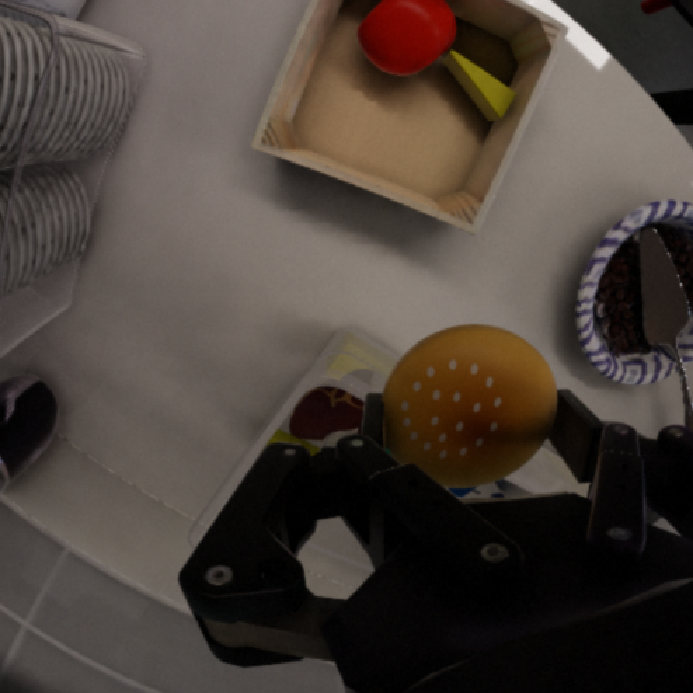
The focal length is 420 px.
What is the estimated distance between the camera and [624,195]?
9.86 inches

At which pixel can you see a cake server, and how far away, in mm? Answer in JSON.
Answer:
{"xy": [655, 284], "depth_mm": 246}

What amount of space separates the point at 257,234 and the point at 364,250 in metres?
0.077

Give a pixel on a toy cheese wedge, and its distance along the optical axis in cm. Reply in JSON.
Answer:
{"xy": [490, 91], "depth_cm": 20.2}

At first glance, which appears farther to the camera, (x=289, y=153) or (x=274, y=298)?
(x=274, y=298)

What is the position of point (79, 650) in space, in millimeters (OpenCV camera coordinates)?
(-250, 278, 263)

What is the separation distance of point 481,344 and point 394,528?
0.229ft

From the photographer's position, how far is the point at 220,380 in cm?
34.9

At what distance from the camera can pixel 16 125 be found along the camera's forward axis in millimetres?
155

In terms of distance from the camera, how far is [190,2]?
212 millimetres

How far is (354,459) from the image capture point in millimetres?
107

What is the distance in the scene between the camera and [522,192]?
260mm

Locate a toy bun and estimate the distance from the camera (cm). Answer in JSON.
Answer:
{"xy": [504, 386], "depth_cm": 13.7}

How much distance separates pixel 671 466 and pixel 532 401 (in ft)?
0.180

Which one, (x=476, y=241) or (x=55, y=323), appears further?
(x=55, y=323)

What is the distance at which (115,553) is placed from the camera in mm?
353

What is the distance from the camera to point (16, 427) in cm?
30.8

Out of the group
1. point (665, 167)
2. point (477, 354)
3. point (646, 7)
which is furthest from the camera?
point (646, 7)

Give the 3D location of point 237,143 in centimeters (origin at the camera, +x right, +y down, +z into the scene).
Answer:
(-7.7, -13.7, 26.0)

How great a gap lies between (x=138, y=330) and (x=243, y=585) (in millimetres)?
317
